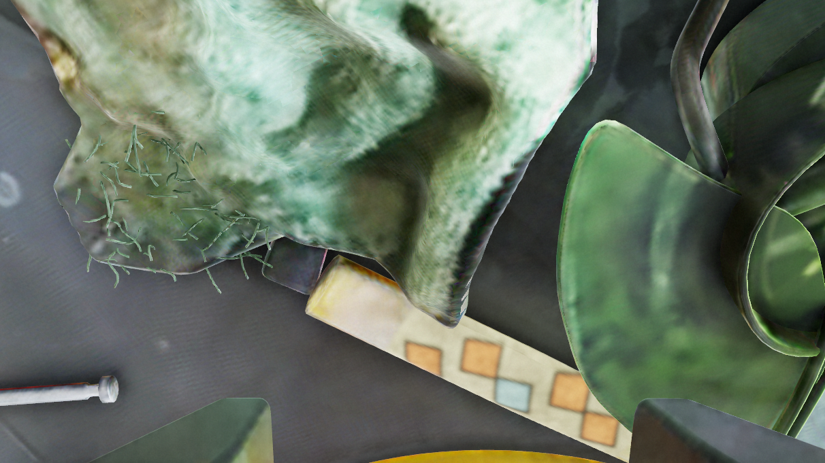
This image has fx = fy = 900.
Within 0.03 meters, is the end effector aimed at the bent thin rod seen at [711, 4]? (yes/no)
No
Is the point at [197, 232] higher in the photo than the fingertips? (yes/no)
Yes
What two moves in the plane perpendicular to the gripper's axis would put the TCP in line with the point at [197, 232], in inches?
Left by 1.8 inches and down by 1.1 inches
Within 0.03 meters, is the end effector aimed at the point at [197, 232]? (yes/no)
No
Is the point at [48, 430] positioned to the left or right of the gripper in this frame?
Left
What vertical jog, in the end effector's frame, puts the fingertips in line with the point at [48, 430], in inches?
Down by 3.8 inches
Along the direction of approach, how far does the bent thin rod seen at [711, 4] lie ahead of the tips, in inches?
About 4.2 inches
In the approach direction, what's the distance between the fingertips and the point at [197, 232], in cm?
About 11.5 centimeters
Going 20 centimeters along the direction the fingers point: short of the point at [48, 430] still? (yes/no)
No
